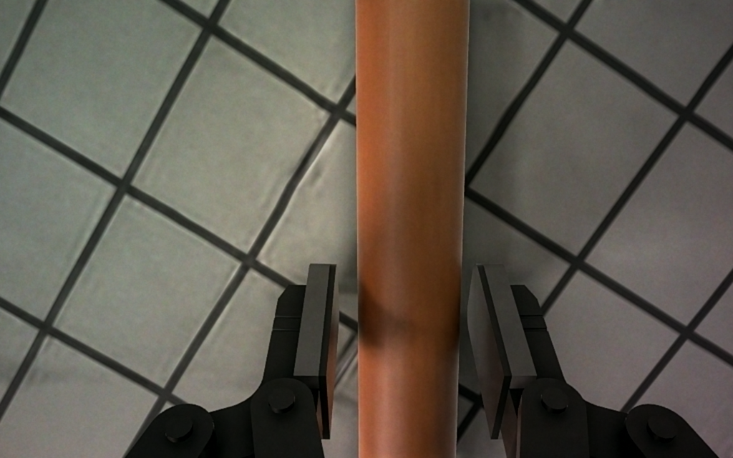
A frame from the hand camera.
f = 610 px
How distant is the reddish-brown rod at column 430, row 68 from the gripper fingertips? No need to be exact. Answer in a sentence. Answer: The Euclidean distance from the gripper fingertips to the reddish-brown rod is 0.06 m.
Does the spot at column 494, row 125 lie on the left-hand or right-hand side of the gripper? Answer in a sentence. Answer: To grasp the spot at column 494, row 125, the jaws have to slide right.
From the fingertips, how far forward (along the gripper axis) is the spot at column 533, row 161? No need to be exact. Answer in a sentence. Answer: Only counting the approach direction, the spot at column 533, row 161 is forward of the fingertip plane by 0.03 m.
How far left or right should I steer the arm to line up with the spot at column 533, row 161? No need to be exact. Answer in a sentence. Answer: Seen from the wrist camera, the spot at column 533, row 161 is offset from the fingertips by 0.03 m to the right.
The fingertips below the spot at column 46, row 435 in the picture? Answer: No.
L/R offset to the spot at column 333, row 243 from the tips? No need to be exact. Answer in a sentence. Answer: Relative to the jaws, the side-to-side position of the spot at column 333, row 243 is 0.02 m to the left.
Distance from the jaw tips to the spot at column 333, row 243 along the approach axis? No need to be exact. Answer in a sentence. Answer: Along the tool axis, the spot at column 333, row 243 sits beyond the tool tip by 0.02 m.
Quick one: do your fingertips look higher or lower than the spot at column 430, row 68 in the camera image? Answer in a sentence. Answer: In the camera image, the fingertips appear lower than the spot at column 430, row 68.
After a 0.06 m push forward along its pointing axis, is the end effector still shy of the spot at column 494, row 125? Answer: no
